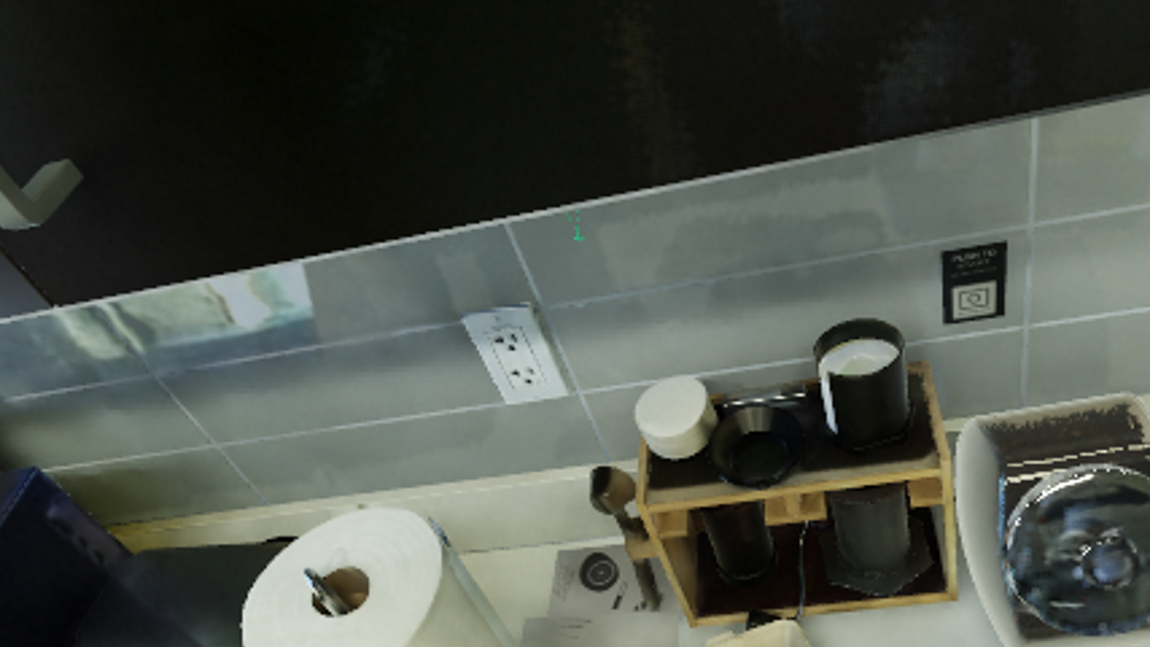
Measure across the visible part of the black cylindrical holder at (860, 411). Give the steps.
Physical size ≈ 6.0 cm
Edges: (829, 388), (907, 383)
Size in pixels = √((907 - 829)² + (388 - 383)²) = 78 px
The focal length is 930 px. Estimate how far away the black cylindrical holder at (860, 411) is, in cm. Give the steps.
Depth = focal length × physical size / size in pixels = 930 × 6.0 / 78 = 71.5 cm
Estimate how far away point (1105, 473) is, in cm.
67.0
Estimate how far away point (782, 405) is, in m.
0.80
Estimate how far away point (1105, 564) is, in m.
0.66
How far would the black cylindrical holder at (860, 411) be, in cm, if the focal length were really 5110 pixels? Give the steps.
Depth = focal length × physical size / size in pixels = 5110 × 6.0 / 78 = 393.1 cm
